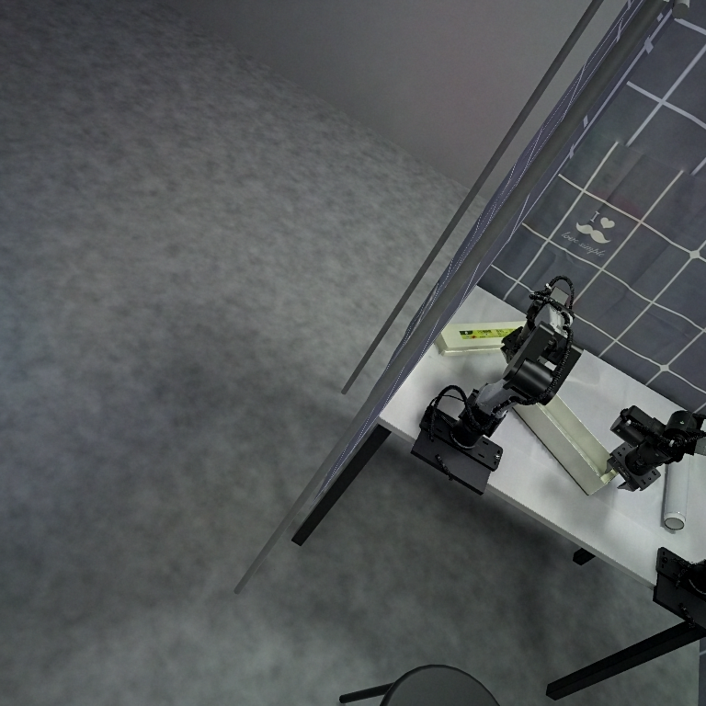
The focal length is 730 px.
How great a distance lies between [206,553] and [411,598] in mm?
634

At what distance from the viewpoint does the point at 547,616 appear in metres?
2.347

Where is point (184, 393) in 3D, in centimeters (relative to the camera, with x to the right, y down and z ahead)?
(-54.1, 13.1, 234.0)

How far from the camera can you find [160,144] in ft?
9.890

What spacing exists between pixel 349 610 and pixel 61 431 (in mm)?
983

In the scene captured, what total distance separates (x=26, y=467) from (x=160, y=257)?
3.081ft

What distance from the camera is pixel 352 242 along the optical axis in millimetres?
3098

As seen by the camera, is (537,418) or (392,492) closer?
(537,418)

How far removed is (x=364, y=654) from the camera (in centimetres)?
204.8

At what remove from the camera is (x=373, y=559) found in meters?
2.238

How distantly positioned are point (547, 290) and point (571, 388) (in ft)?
1.361

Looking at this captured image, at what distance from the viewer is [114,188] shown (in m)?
2.767

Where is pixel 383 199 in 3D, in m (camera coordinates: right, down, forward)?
(0.142, -0.705, 3.360)

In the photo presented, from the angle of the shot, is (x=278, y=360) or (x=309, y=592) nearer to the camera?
(x=309, y=592)

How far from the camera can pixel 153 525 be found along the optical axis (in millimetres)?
2046

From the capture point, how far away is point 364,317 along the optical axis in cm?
285.3

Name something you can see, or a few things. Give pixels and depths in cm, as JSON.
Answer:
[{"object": "long white tube", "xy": [678, 506], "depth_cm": 171.7}]

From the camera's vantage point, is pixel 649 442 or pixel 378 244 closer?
pixel 649 442
